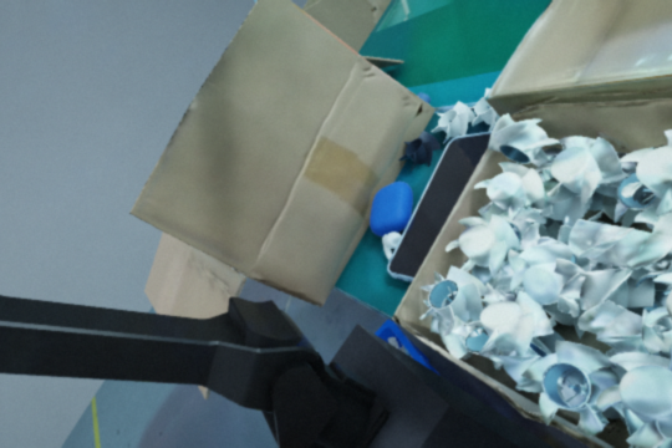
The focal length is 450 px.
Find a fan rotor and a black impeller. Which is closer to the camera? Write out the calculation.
Fan rotor: pixel (507, 137), depth ≈ 31.5 cm
Black impeller: pixel (421, 149), depth ≈ 51.1 cm
Compare the depths: 31.5 < 51.1
Closer to the camera: fan rotor
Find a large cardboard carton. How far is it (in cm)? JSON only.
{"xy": [263, 194], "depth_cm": 46.7}
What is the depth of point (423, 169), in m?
0.518
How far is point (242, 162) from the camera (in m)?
0.454
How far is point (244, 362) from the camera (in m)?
0.316
